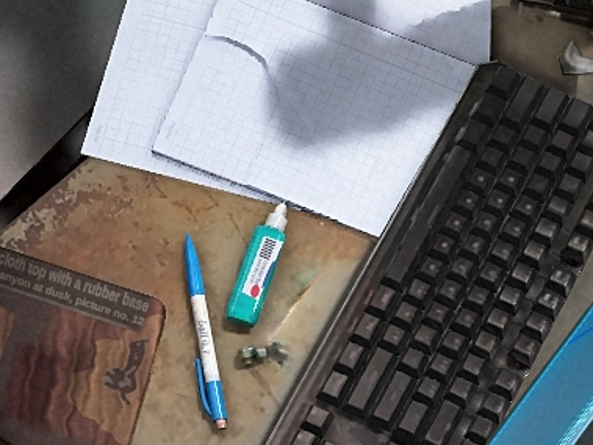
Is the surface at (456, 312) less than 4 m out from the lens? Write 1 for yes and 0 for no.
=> 1
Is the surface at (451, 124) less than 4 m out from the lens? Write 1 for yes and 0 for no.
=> 1
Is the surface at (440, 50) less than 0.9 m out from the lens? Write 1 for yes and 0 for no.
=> 0
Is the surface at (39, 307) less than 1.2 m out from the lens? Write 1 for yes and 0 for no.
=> 0
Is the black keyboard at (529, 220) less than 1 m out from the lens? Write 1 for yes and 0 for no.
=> 0
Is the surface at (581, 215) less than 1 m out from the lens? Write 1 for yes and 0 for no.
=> 0
